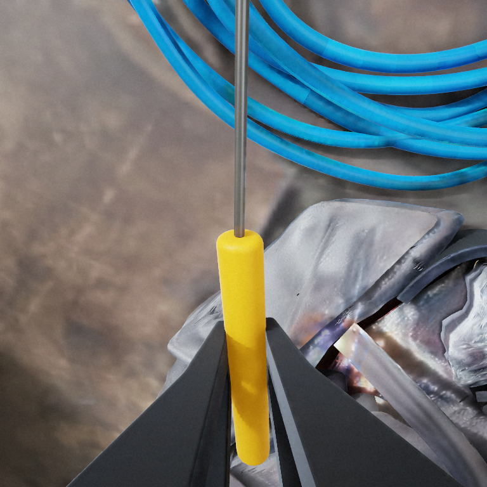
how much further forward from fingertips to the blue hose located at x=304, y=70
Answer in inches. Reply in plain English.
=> Approximately 4.3 inches.
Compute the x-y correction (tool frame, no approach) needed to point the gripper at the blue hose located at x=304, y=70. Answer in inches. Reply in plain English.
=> About 1.2 inches to the right and 2.6 inches up.
